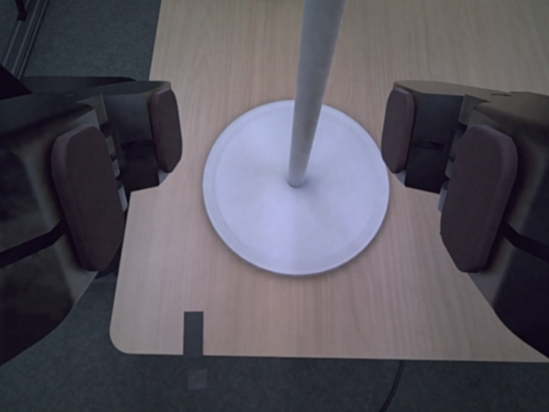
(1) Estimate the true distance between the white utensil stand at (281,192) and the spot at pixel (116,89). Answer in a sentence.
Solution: I'd say 25.1 centimetres.
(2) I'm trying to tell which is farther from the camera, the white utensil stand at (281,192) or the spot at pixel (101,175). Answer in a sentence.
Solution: My answer is the white utensil stand at (281,192).
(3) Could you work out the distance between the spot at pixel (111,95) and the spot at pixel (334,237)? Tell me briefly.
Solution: Just about 27.7 centimetres.
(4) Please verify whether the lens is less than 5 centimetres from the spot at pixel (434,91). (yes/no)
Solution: No.
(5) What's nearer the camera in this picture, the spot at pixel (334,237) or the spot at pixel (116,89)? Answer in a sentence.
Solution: I'd say the spot at pixel (116,89).
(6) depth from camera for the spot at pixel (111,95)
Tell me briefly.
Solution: 10.0 centimetres from the camera.
